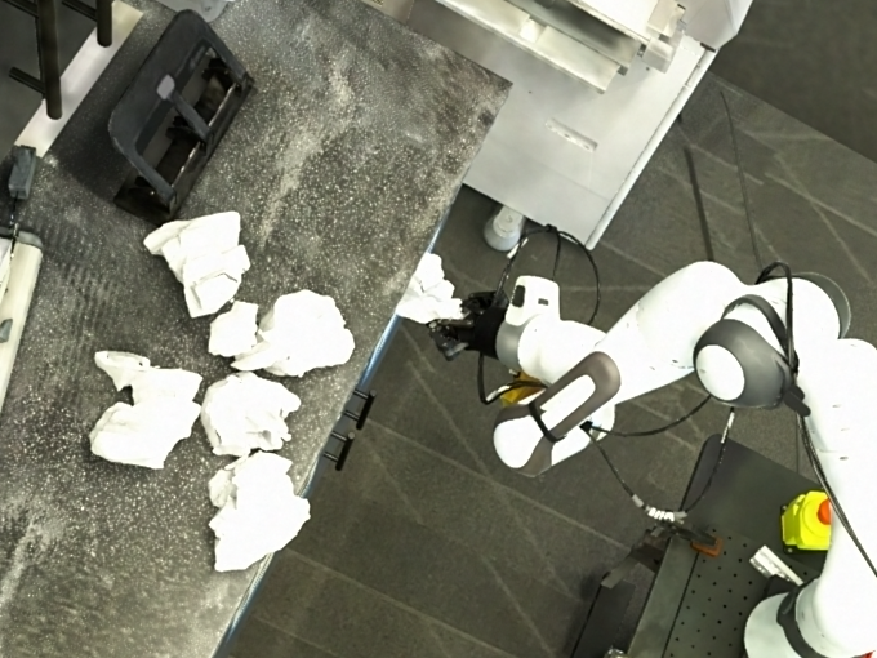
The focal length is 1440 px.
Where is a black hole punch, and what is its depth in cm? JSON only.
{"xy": [182, 107], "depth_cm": 188.3}
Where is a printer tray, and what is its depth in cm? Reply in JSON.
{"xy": [534, 40], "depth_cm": 213.0}
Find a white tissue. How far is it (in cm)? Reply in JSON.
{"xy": [213, 269], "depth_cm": 184.9}
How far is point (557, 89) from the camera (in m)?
2.65
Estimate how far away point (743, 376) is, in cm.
159.3
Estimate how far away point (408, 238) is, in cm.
202.2
